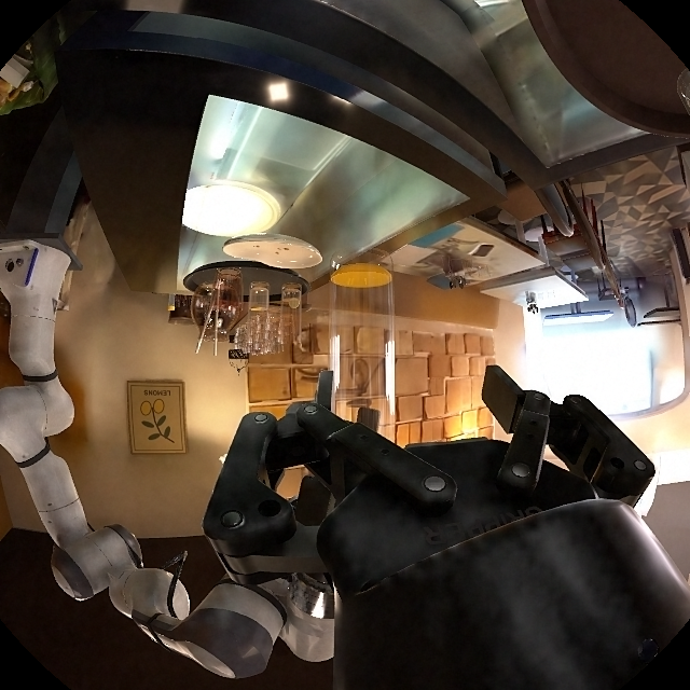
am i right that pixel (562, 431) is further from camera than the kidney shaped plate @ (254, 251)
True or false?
false
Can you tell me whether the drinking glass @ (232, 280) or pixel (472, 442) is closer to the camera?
pixel (472, 442)
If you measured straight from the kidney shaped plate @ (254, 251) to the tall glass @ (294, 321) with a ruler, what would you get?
28.2 centimeters
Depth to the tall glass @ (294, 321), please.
81.0 centimeters
